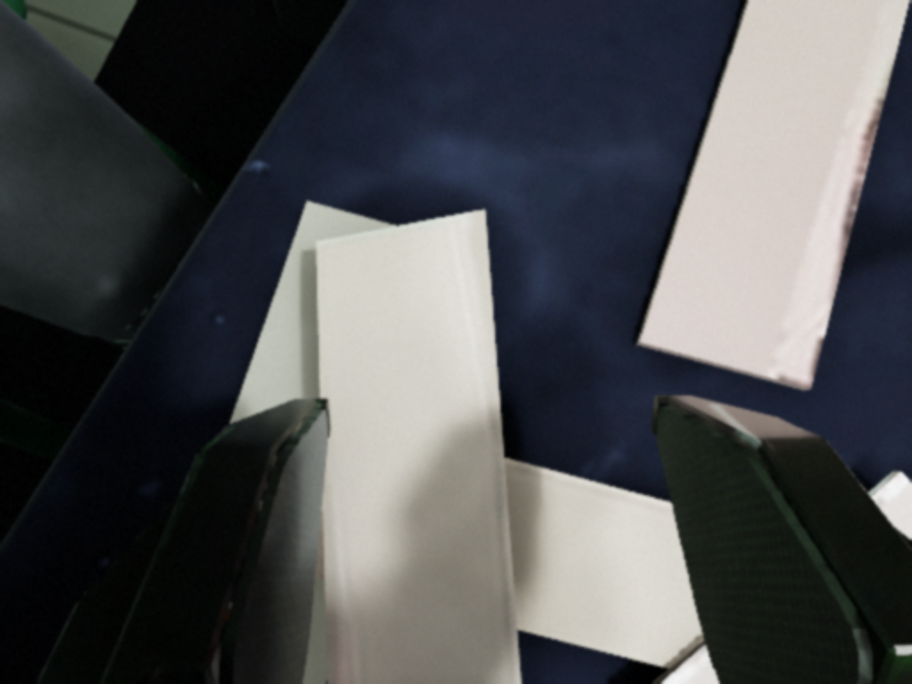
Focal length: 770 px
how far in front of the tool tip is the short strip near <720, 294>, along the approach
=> Ignoring sideways offset, the short strip near <720, 294> is ahead of the fingertips along the gripper's axis by 4.7 centimeters.
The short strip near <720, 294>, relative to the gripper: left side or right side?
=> Measured against the claw, the short strip near <720, 294> lies right.
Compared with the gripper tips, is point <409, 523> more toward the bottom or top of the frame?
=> Point <409, 523> is nearer the bottom of the frame than the gripper tips.
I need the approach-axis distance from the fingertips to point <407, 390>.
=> Point <407, 390> lies ahead of the gripper tips, along the gripper axis, by 2.6 centimeters.
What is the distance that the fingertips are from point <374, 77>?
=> Point <374, 77> sits 8.8 centimeters from the gripper's fingertips.
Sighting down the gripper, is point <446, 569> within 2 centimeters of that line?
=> nope
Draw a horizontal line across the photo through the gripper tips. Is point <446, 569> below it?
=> Yep.
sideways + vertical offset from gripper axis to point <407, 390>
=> To line the gripper up with point <407, 390> in its own frame, it should move 1.4 centimeters to the left and 1.1 centimeters down.
